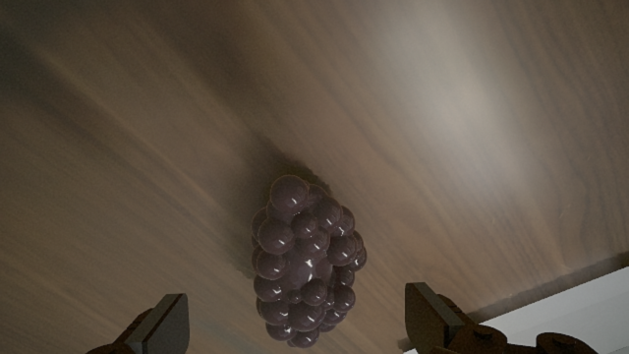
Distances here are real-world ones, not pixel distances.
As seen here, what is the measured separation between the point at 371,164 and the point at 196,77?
11.7 centimetres

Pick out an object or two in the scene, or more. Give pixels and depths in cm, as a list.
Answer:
- dark purple grapes [296, 298]: 20.7 cm

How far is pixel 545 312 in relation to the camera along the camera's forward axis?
1.033 ft

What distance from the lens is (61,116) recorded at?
0.649 ft

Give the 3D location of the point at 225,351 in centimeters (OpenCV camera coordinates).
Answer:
(-7.9, 15.5, 31.7)

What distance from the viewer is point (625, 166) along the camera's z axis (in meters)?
0.248

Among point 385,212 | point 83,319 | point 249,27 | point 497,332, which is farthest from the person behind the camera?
point 83,319

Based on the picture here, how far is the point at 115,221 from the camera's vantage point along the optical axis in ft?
0.776

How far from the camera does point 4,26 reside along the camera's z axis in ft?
0.568

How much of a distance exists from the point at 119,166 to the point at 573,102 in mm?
280

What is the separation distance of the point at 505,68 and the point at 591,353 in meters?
0.163

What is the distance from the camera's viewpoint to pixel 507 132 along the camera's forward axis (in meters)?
0.226

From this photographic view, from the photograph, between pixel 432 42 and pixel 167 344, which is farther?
pixel 432 42

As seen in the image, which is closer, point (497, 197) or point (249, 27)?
point (249, 27)

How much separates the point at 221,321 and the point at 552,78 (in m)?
0.293

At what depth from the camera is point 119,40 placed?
18.1 cm

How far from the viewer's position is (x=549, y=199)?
0.257 metres

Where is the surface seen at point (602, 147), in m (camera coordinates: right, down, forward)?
(0.192, -0.019, 0.238)
